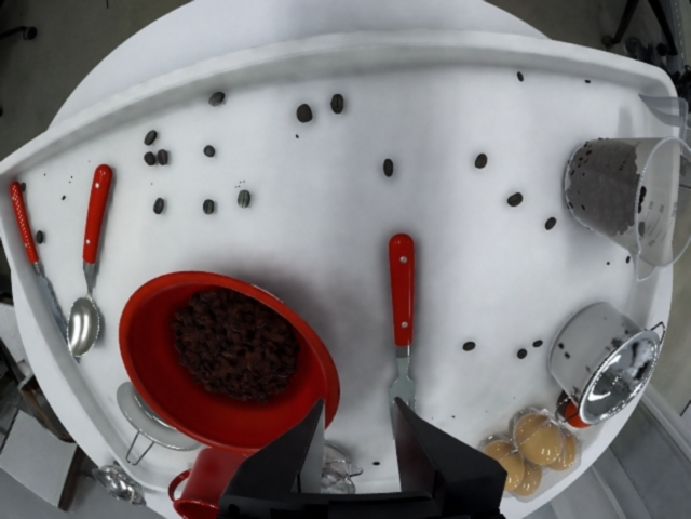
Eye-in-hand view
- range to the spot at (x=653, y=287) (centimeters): 20
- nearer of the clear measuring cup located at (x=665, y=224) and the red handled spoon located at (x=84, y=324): clear measuring cup
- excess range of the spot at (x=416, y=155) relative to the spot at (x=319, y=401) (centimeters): 5
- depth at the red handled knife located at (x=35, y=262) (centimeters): 22
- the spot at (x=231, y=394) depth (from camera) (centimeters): 24
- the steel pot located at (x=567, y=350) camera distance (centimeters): 22
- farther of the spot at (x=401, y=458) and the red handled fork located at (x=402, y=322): red handled fork located at (x=402, y=322)
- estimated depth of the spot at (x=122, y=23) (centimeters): 70
